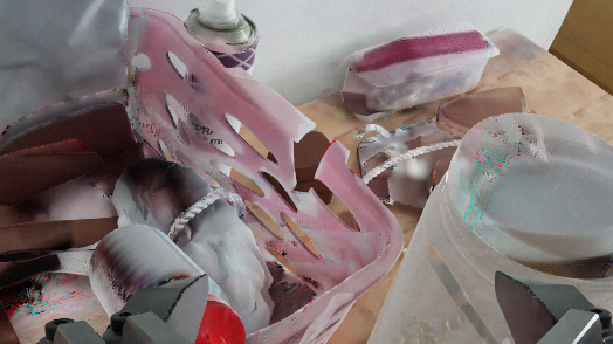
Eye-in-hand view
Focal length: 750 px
Is point (128, 53) left or right of the gripper, and by how much? Give it in m. Return JSON. Use signs: + is right.
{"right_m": -0.146}
Which is closer to the gripper's jaws: the pink plastic basket at (339, 279), or the grey round lid at (523, 200)? Return JSON.
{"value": "grey round lid"}
Point (22, 166): nearer than 0.1 m to the end effector's fingertips? Return JSON.
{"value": false}
Distance from the jaw tips to point (128, 53) along the approach axis? Give it in m. Return JSON.
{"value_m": 0.284}
